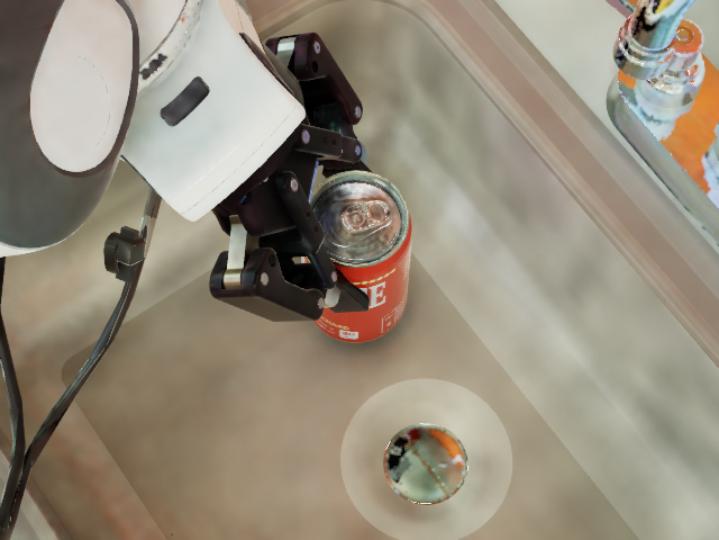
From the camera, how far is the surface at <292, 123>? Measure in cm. 58.8 centimeters
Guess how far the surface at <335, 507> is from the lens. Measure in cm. 79.9 centimeters
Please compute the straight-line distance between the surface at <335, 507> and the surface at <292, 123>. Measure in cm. 27.9 centimeters
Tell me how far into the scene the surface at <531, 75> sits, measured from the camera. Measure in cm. 77.1 centimeters
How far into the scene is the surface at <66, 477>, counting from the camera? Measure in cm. 79.3 centimeters
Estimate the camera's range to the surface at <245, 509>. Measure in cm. 79.7 centimeters
